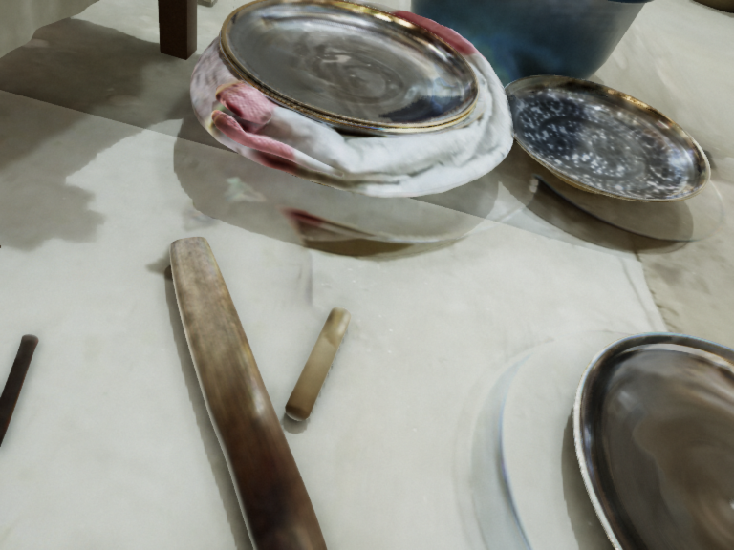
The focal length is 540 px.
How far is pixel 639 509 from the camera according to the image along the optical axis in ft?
1.415

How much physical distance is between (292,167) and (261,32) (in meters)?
0.265

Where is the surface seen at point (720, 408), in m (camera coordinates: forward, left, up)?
(0.529, -0.348, -0.131)

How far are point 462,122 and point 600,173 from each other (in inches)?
9.65

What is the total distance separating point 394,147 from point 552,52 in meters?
0.441

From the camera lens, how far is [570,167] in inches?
29.04

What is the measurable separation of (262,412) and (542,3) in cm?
71.8

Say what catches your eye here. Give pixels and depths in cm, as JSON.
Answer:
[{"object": "speckled plate", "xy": [553, 117], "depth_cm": 82.7}, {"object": "brown wooden bar", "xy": [229, 394], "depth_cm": 38.9}, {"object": "dark brown tapered rod", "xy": [9, 393], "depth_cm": 37.7}, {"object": "wooden peg", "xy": [308, 391], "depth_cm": 42.0}]

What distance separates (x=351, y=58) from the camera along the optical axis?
723mm

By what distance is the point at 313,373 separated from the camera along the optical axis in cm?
43.1

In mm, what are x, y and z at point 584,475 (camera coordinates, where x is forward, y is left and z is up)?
(409, -166, -153)

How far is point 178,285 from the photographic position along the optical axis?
45.3 cm

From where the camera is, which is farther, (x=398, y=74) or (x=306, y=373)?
(x=398, y=74)

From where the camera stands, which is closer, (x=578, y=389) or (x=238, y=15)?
(x=578, y=389)

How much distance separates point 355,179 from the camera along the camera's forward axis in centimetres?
54.0

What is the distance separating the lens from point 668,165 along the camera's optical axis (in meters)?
0.781

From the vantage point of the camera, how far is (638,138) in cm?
82.6

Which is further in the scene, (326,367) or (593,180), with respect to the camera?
(593,180)
